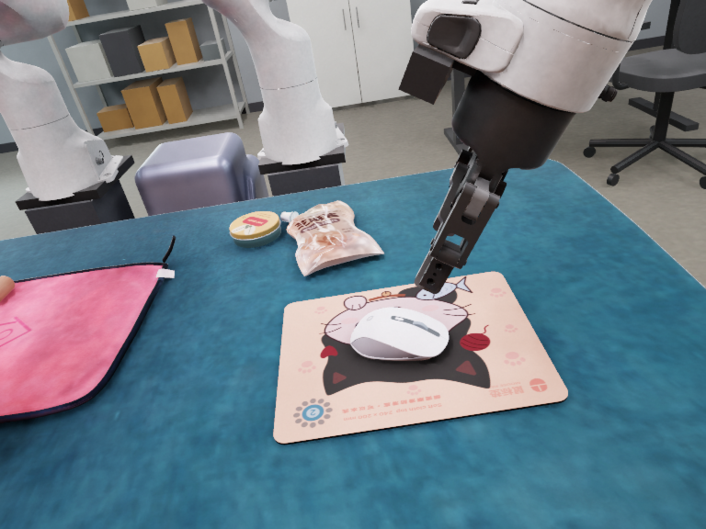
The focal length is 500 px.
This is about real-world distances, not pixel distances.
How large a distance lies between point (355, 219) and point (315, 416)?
381 millimetres

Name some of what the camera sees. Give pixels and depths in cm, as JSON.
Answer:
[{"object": "cartoon mousepad", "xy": [481, 359], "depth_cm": 47.6}, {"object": "spouted pouch", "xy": [339, 241], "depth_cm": 66.5}, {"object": "white mouse", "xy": [376, 334], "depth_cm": 48.7}]

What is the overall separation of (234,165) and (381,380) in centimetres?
73.3

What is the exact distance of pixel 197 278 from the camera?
0.686 m

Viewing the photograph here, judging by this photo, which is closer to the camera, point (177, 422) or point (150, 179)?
point (177, 422)

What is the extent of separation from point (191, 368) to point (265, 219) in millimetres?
287

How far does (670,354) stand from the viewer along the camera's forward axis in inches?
17.82

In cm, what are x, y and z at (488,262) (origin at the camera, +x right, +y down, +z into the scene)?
(16.6, -0.3, 61.8)

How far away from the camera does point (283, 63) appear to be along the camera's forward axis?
893 millimetres

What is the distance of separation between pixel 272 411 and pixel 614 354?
318 mm

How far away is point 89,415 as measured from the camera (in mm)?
493

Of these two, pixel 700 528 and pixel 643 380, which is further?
pixel 643 380

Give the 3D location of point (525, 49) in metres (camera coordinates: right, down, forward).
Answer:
(0.102, -0.127, 0.297)

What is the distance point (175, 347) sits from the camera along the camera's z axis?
1.853ft

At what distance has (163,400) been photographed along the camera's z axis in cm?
49.6

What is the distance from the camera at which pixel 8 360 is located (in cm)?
57.9

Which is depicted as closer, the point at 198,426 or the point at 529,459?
the point at 529,459

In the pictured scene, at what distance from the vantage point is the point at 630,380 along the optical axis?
434mm
